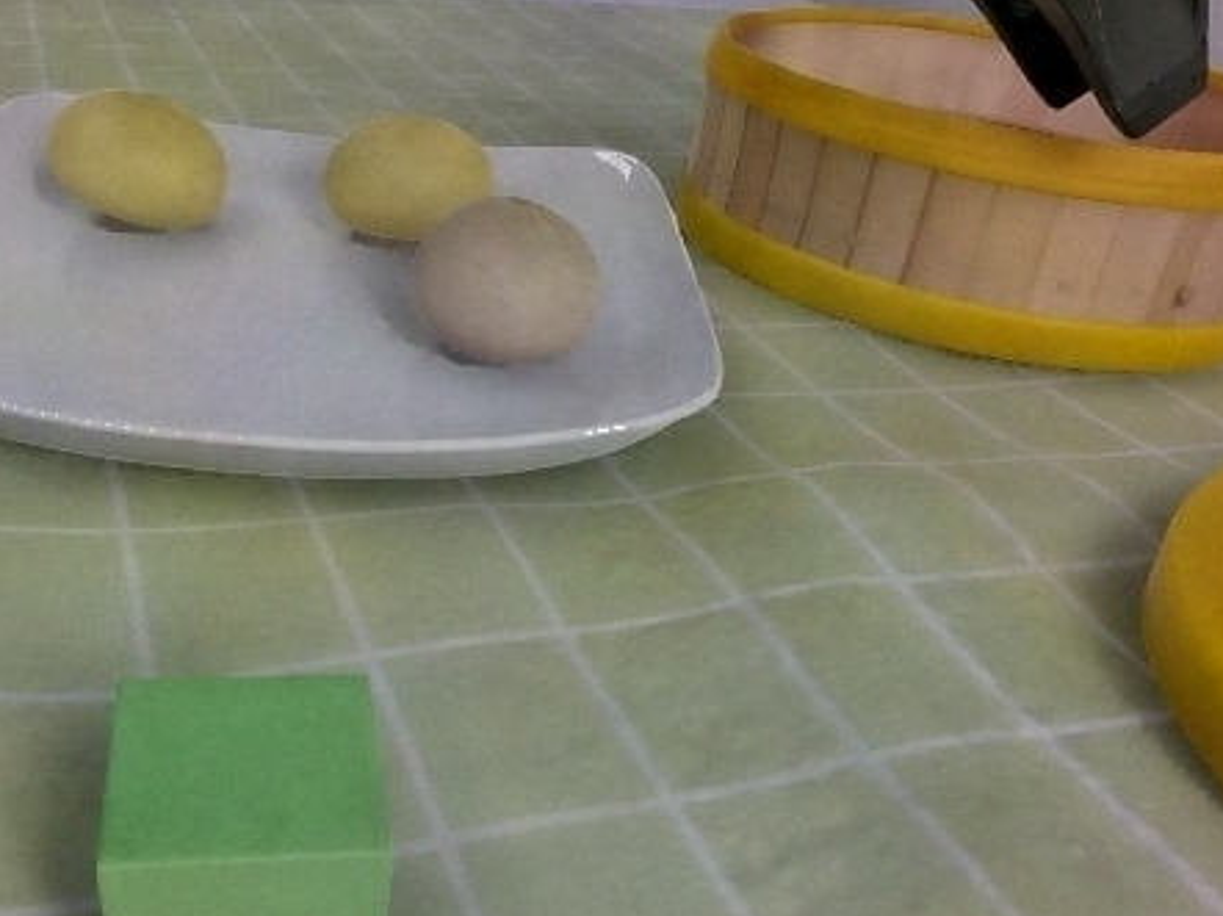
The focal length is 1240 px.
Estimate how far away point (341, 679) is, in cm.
17.1
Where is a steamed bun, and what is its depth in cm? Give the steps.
Pixel: (504, 247)
Edges: (418, 251), (600, 312)
Size in pixels = √((600 - 418)² + (312 - 251)²) = 192 px
Physical size ≈ 5.0 cm
Distance from the camera = focal length × physical size / size in pixels = 1240 × 5.0 / 192 = 32.3 cm
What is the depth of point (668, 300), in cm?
36.8
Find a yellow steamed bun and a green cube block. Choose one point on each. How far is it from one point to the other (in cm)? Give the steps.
Yellow steamed bun: at (374, 172), depth ≈ 37.8 cm
Green cube block: at (197, 792), depth ≈ 15.0 cm
Gap across the image ≈ 14.8 cm
Depth gap = 37.8 - 15.0 = 22.8 cm
Total distance = √(gap across the image² + depth gap²) = √(14.8² + 22.8²) = 27.2 cm
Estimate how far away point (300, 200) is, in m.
0.435
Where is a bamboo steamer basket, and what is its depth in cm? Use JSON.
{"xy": [897, 233], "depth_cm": 38.4}
